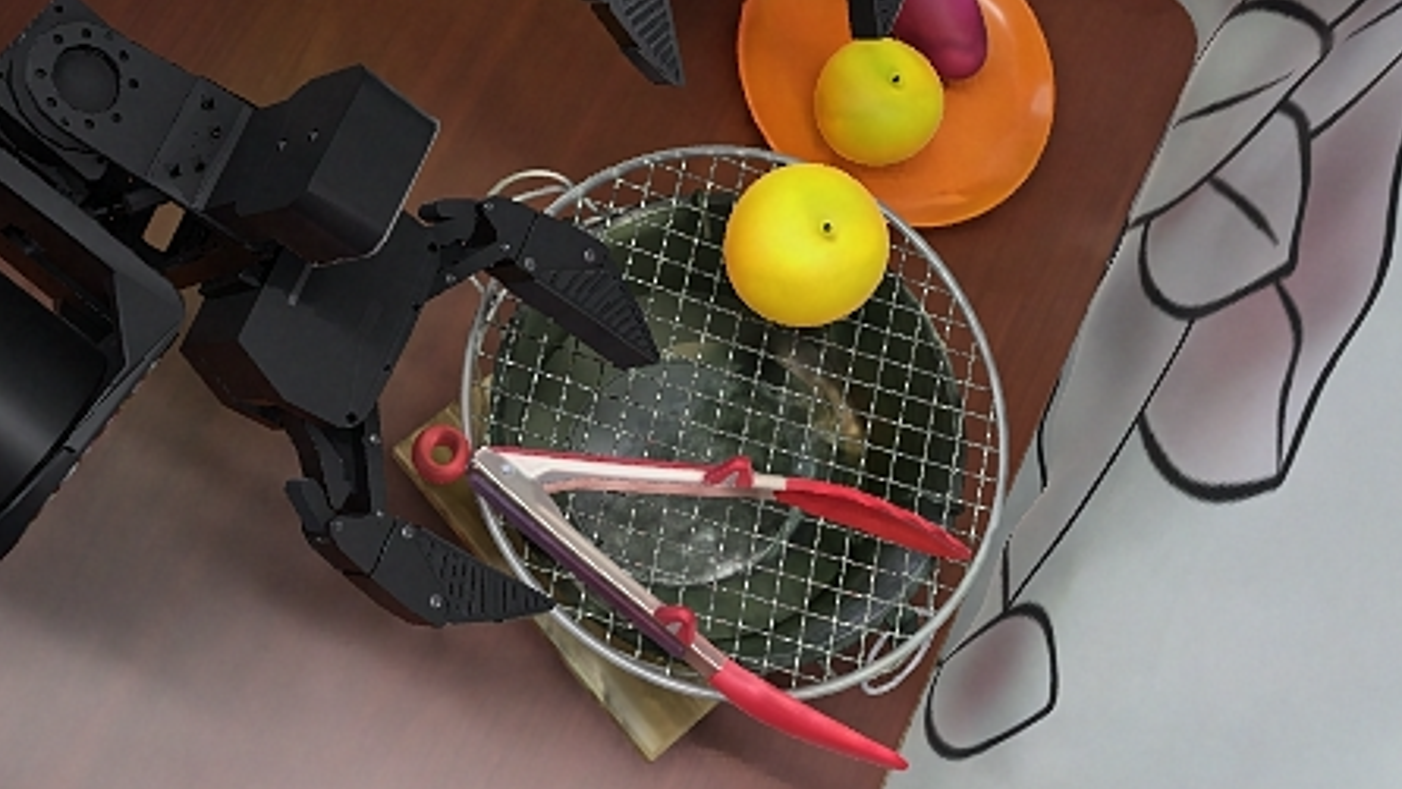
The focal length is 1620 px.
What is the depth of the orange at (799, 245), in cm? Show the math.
True size ≈ 7.4 cm
Endpoints: (723, 245), (889, 245)
Size in pixels = 889 − 723 = 166 px
Depth = focal length × true size ÷ size in pixels = 1620 × 7.4 ÷ 166 = 72.2 cm
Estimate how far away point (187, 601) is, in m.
0.84
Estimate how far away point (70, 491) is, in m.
0.84
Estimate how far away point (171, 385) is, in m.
0.86
